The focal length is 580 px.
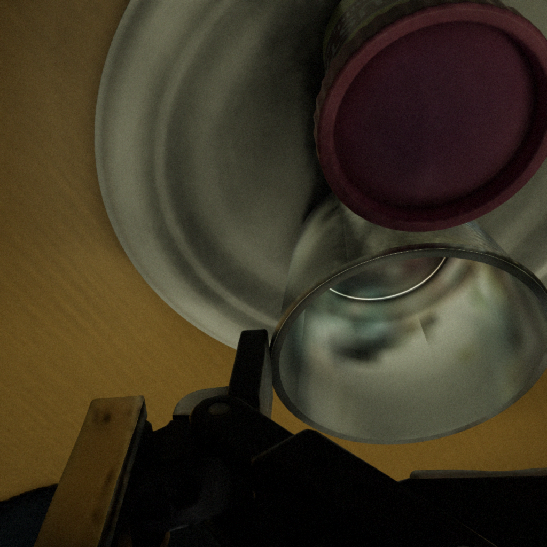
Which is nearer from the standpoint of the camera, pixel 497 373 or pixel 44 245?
pixel 497 373

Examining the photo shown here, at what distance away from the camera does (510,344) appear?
0.584 ft

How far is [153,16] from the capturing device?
0.141 m

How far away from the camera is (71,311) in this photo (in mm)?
227

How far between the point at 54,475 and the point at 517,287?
0.246m

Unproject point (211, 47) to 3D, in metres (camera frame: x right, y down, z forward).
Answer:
(-0.017, -0.061, 0.158)

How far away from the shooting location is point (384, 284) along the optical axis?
21.7 centimetres

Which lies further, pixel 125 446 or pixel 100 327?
pixel 100 327

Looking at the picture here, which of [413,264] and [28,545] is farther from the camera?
[28,545]

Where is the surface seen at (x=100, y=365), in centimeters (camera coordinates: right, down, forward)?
(-7.3, 3.9, 24.7)

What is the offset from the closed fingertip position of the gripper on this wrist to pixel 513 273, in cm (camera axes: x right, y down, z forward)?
(1.6, -1.8, -2.8)

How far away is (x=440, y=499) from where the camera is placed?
91 mm

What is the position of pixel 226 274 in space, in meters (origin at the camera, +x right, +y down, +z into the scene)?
(-0.016, 0.000, 0.205)

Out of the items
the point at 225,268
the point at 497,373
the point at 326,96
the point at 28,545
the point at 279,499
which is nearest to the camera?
the point at 279,499

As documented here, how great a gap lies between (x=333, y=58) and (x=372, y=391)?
11.2 cm

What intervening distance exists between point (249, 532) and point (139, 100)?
0.358 feet

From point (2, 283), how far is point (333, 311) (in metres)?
0.124

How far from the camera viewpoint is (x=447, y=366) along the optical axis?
0.196 meters

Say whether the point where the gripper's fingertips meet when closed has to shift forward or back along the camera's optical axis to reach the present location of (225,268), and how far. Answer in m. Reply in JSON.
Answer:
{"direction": "forward", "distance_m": 0.033}

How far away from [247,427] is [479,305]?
0.372 ft

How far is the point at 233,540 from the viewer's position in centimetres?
11.3

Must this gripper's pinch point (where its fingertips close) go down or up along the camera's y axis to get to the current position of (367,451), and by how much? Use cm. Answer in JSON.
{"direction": "down", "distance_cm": 7.2}

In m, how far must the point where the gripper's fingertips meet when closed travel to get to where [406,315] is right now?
0.045

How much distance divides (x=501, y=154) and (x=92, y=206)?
0.429ft

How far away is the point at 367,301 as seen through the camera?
0.221 meters

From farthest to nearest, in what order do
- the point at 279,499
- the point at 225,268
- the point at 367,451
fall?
the point at 367,451
the point at 225,268
the point at 279,499

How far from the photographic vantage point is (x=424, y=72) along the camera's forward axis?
11.7 centimetres
